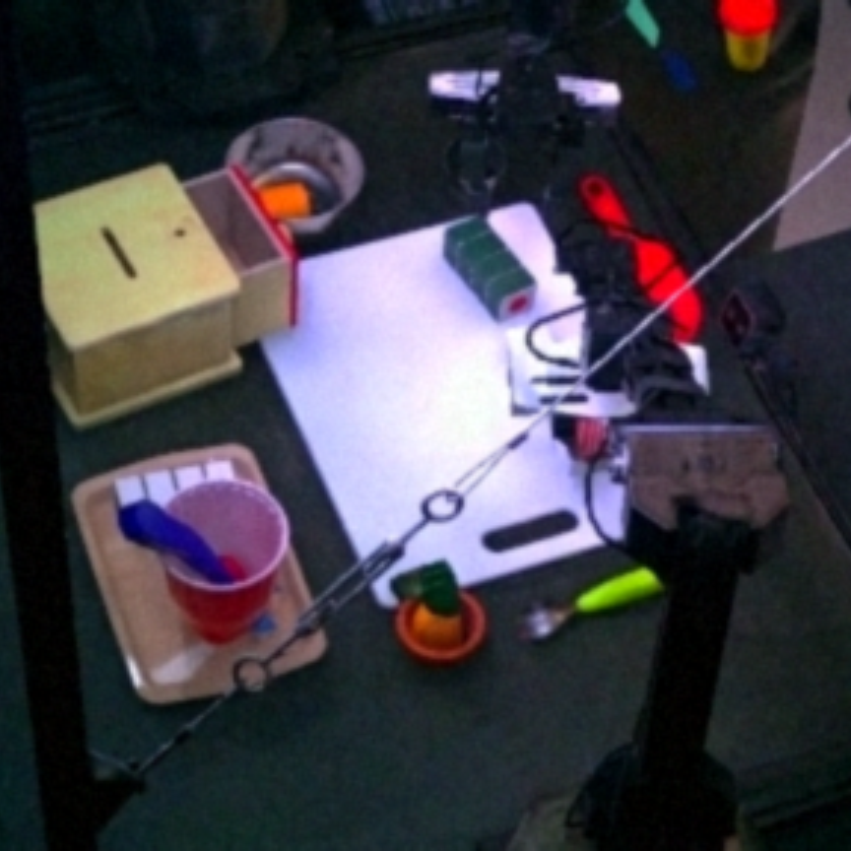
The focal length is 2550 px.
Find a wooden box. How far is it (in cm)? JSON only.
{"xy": [110, 273], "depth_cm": 202.7}
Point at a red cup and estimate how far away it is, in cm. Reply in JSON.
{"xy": [231, 616], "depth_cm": 190.0}
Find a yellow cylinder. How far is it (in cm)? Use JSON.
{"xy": [749, 42], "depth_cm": 259.9}
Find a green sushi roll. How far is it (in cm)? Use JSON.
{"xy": [471, 255], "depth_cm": 216.8}
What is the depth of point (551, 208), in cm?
207.6
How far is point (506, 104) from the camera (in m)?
1.94
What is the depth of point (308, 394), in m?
2.11
